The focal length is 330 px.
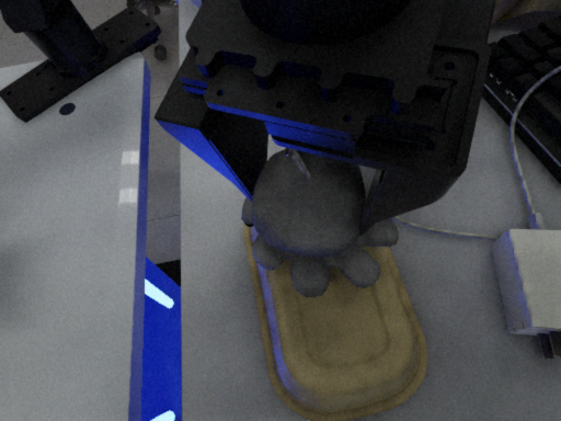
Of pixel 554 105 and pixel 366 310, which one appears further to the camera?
pixel 554 105

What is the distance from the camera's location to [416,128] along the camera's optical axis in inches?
3.59

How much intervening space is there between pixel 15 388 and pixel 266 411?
0.636ft

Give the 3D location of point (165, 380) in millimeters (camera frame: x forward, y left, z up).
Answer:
(625, 215, -319)

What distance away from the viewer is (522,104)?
0.925 feet

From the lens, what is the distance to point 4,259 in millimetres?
304

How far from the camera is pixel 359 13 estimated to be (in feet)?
0.288

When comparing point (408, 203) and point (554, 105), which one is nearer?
point (408, 203)

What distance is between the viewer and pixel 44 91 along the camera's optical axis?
0.391m

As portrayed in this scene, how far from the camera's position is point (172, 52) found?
1564 mm

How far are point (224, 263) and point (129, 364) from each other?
10.4 centimetres

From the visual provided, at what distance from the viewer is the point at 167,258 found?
1099mm

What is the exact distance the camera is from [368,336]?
19.9 centimetres

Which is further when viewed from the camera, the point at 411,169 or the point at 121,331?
the point at 121,331

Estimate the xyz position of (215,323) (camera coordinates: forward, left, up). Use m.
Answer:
(0.260, 0.051, -0.088)

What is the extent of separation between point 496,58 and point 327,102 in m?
0.300

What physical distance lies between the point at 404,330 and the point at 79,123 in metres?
0.386

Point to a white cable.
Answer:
(528, 195)
